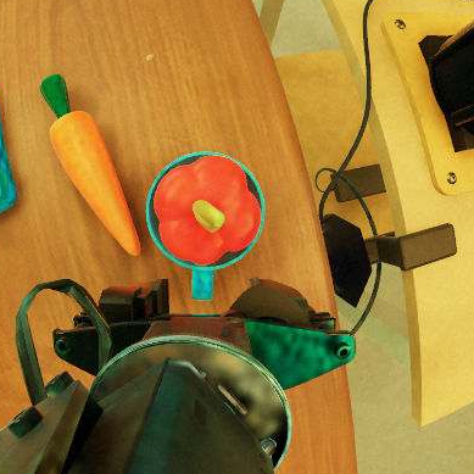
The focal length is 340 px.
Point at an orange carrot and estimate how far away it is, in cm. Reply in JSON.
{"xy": [72, 141], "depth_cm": 16.5}
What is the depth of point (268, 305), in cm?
10.7
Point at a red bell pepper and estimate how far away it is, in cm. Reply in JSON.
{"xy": [200, 218], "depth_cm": 12.7}
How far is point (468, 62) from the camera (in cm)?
13.6
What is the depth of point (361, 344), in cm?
93.1
